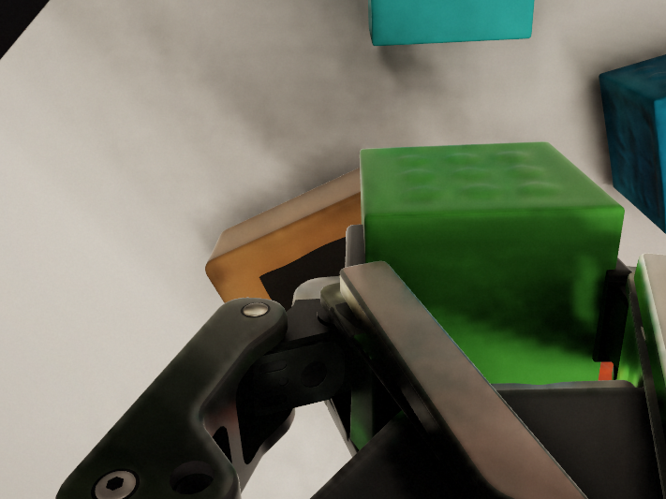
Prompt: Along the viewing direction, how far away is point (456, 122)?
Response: Estimated at 27.7 centimetres.

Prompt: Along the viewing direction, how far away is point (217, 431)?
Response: Estimated at 10.5 centimetres.

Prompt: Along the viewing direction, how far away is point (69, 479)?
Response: Estimated at 8.1 centimetres.

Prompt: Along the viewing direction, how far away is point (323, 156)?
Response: Estimated at 28.6 centimetres.

